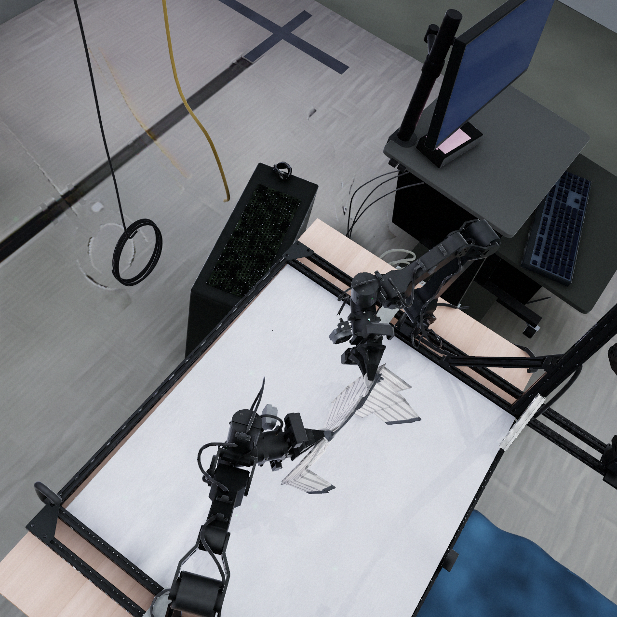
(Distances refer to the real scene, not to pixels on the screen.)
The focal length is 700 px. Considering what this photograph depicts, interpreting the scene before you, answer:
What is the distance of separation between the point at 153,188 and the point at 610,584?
231.0cm

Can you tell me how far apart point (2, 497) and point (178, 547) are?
3.257ft

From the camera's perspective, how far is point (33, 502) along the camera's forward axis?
2.211m

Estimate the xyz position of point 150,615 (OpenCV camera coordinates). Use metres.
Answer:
(-0.313, 0.609, 1.392)

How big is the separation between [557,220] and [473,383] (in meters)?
0.621

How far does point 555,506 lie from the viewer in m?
2.542

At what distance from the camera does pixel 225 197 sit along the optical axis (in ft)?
9.893

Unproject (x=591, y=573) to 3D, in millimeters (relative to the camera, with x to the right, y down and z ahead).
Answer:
(983, 921, 2433)

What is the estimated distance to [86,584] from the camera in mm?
1422

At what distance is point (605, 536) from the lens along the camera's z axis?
8.256ft

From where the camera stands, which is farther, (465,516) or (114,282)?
(114,282)

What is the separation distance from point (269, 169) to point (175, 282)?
623 millimetres

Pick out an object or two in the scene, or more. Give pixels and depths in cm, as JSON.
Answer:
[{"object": "keyboard", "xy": [565, 200], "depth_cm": 214.4}]

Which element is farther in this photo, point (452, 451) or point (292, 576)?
point (452, 451)

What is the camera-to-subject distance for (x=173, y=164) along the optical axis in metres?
3.057

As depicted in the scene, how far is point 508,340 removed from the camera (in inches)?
114.11

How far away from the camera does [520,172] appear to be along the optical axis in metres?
2.099

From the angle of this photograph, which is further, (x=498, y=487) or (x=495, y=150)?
(x=498, y=487)
